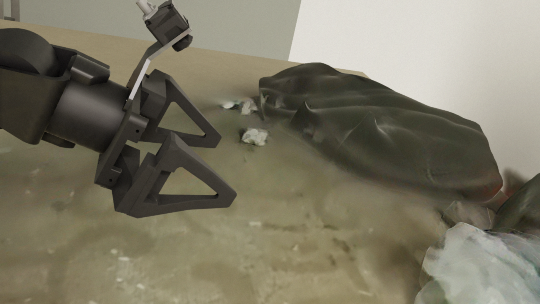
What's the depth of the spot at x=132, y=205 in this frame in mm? ~349 millimeters
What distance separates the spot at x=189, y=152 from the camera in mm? ~351 millimeters
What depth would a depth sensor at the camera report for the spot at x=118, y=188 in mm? ~357 millimeters
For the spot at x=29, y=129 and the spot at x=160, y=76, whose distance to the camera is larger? the spot at x=160, y=76
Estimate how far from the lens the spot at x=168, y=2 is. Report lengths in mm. ~359 millimeters
